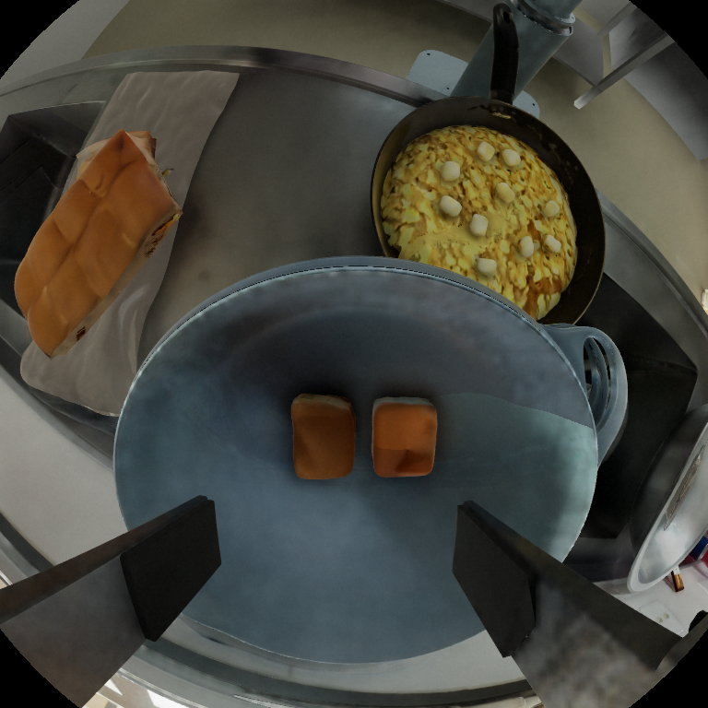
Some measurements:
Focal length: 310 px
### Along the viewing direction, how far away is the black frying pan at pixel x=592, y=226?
264 millimetres

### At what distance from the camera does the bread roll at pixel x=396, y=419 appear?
284 millimetres

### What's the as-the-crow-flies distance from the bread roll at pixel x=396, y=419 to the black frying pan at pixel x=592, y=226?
319 millimetres

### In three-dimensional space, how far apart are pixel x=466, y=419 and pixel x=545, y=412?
114 millimetres

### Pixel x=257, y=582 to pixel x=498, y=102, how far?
546 millimetres

